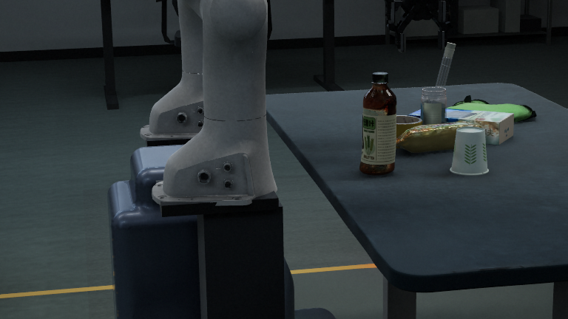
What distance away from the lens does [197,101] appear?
2.378 meters

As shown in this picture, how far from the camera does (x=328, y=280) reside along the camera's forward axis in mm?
3685

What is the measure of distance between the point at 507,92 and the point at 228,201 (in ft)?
4.120

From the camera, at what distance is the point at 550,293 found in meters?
3.529

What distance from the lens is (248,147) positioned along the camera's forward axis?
75.03 inches

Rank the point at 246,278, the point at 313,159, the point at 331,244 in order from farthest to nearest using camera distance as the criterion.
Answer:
the point at 331,244, the point at 313,159, the point at 246,278

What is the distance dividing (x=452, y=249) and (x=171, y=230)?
0.612 meters

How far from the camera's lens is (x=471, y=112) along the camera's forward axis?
2.425 metres

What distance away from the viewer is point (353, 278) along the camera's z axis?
12.121ft

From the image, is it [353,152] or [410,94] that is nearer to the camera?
[353,152]

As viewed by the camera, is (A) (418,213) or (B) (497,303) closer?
(A) (418,213)

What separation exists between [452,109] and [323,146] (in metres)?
0.325

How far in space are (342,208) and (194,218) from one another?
319 mm

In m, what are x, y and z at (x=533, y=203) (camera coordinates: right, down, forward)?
(0.435, 0.077, 1.914)

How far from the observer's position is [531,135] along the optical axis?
2.421m

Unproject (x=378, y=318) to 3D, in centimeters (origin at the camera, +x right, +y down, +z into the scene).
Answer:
(28.8, 48.6, 335.3)

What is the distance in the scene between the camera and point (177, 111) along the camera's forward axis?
2381 millimetres
